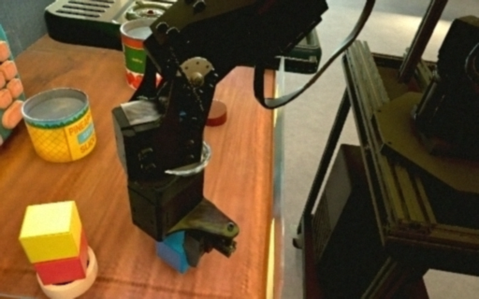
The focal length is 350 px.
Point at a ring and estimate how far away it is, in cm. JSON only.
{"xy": [65, 292], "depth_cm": 26.4}
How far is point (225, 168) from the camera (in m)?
0.40
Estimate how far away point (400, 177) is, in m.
0.41
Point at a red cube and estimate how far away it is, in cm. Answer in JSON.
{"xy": [73, 273], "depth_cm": 25.9}
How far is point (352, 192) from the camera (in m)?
0.70
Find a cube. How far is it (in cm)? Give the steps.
Location: (47, 234)
Edge pixels: (19, 235), (81, 228)
Apparent size = √((81 - 19)² + (235 - 228)²) = 62 px
Real size ≈ 4.1 cm
Depth = focal length · real size / apparent size = 350 · 4.1 / 62 = 23.1 cm
